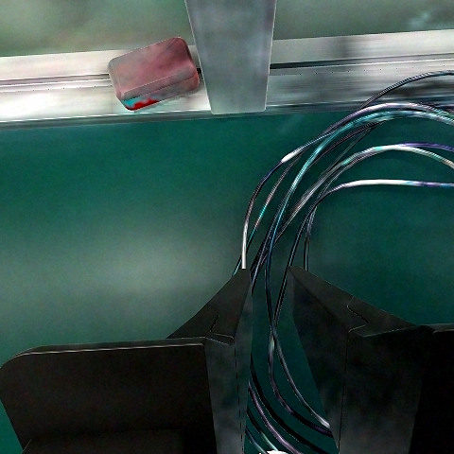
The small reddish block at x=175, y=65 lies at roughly 13.1 cm from the camera.
